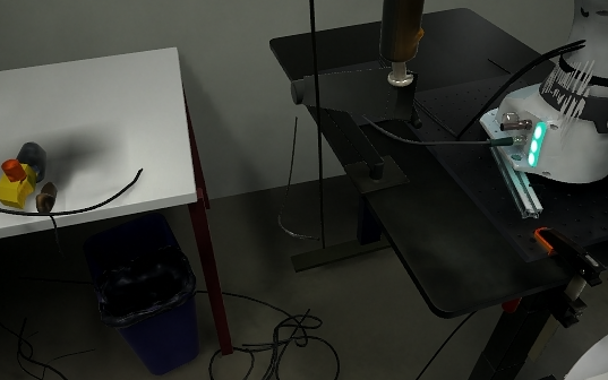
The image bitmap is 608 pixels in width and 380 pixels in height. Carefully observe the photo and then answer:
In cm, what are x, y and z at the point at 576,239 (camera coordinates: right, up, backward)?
(39.6, -7.2, -67.5)

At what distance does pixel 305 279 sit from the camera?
5.663 ft

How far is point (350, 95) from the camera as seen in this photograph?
1.464 ft

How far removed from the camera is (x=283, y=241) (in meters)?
1.87

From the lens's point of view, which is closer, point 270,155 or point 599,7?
point 599,7

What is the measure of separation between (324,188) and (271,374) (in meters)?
0.92

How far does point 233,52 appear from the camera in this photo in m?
1.65

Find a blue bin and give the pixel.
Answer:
(142, 299)

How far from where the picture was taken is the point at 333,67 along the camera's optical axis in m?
1.11

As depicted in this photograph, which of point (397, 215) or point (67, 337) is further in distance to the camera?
point (67, 337)

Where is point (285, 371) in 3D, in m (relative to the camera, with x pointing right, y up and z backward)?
(-0.059, -0.585, -1.457)

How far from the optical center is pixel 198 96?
1727mm

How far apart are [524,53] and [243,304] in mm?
1178

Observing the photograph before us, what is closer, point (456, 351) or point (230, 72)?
point (456, 351)

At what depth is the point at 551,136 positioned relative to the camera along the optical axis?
70.1cm

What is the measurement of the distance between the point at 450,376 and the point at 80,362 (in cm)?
120.3

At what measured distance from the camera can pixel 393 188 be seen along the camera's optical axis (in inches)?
30.90

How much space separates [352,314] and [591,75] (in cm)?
116.6
